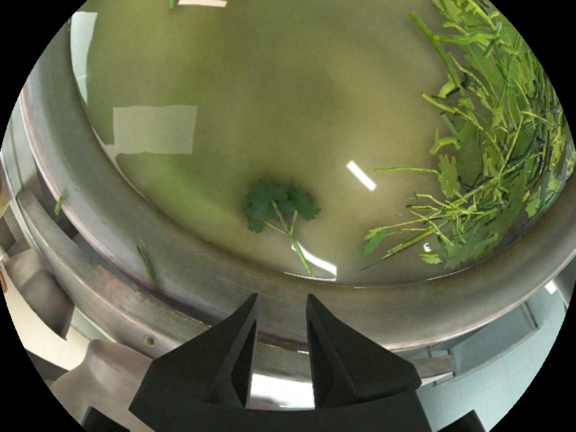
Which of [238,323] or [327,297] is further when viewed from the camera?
[327,297]

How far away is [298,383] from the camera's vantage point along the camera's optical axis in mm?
112

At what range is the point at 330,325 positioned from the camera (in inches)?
2.67

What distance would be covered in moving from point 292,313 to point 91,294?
172mm

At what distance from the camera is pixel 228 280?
156 mm

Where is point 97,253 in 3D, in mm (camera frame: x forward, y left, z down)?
(315, 438, 85)

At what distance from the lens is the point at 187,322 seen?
0.120 metres

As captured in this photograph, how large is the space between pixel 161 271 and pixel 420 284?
0.232 m

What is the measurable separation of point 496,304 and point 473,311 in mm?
30

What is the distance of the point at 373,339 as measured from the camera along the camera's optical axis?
14.6cm

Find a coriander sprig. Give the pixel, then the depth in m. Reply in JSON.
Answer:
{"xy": [272, 193], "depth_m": 0.119}

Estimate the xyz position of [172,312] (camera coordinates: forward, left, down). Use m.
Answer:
(0.121, 0.084, 0.070)

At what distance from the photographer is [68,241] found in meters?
0.110

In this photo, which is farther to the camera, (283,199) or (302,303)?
(302,303)

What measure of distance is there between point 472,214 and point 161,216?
0.817 ft

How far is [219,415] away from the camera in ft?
0.087

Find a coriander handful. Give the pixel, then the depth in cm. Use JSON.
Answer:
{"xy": [496, 136], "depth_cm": 7.6}

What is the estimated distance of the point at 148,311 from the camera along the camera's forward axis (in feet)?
0.367
